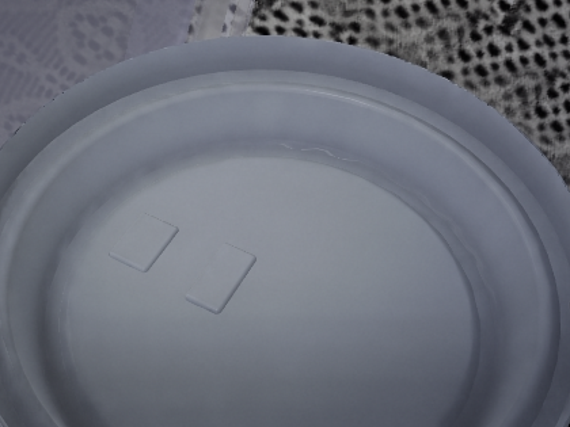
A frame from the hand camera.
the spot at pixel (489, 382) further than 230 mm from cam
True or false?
False
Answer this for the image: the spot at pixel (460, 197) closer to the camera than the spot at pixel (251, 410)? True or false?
False
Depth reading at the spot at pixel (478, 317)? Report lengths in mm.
121 mm
